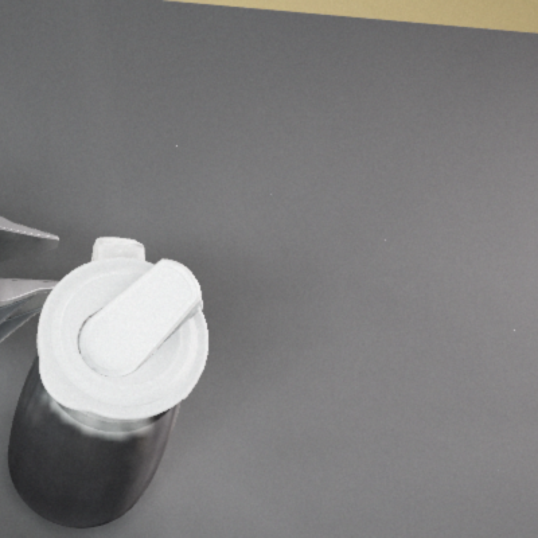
For a 7 cm opening, is the flask lid near (145, 351) narrow enough? (yes/no)
Answer:
no
